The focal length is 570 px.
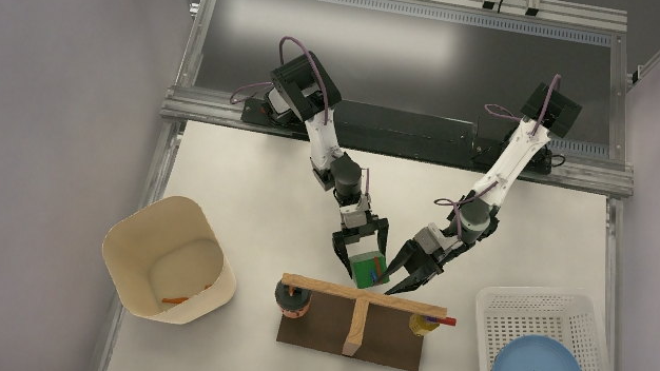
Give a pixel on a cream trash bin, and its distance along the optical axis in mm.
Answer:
(158, 257), 1374 mm

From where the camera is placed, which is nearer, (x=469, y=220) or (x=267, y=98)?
(x=469, y=220)

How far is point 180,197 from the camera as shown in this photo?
116.0 cm

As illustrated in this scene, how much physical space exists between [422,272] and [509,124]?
25.93 inches

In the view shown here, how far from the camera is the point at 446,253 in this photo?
3.299 feet

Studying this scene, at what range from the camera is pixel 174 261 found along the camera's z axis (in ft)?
4.51

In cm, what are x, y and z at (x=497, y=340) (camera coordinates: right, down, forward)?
(38.7, 36.0, 132.0)

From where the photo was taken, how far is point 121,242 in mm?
1192

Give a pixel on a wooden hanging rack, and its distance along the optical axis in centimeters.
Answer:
[372,336], 131.4 centimeters

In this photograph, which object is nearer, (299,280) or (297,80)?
(299,280)

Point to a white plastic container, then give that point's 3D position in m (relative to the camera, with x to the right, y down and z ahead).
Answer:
(580,303), at (0.563, 0.264, 1.281)

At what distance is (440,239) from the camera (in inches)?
38.29

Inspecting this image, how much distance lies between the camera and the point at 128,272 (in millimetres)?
1223

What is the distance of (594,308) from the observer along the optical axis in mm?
1246

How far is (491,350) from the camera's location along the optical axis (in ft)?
4.30

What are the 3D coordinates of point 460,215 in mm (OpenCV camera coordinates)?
(231, 53, 1014)

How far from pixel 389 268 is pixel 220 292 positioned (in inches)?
14.62

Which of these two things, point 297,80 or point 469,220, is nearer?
point 469,220

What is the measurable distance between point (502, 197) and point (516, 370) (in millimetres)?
445

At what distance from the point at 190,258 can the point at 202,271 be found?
0.04 meters
